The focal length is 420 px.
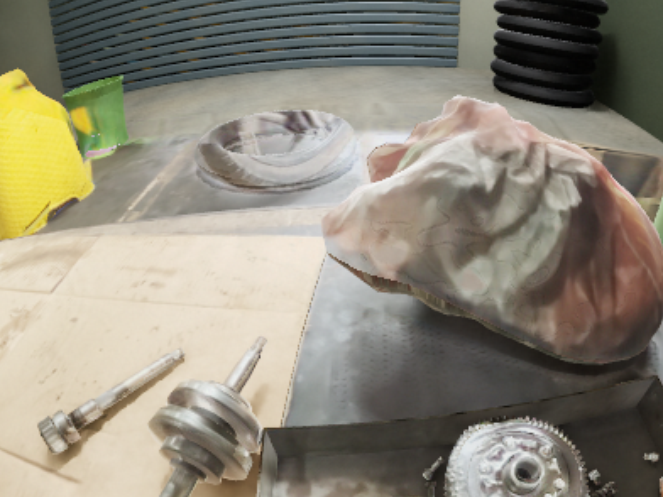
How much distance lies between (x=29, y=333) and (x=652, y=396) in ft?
2.50

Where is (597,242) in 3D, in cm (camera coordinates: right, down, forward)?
(21.2, -0.7, 28.5)

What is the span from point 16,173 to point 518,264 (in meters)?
1.26

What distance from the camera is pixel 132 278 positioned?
0.57 meters

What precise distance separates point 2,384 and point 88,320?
155 millimetres

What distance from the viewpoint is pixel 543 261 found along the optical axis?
0.889ft

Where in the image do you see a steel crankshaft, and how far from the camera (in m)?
(222, 438), 0.274 m

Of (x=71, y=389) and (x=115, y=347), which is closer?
(x=71, y=389)

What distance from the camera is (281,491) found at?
0.30 meters

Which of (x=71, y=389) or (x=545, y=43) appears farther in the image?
(x=545, y=43)

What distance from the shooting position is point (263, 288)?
0.53 metres

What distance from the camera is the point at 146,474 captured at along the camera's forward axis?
1.035 feet

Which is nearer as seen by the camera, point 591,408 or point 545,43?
point 591,408

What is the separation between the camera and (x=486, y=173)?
253 mm

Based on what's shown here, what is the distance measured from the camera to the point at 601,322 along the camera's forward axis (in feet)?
0.97

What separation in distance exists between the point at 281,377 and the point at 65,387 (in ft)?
0.87

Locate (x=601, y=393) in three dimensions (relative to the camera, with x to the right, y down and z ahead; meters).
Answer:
(0.238, 0.128, 0.298)

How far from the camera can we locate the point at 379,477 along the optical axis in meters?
0.31
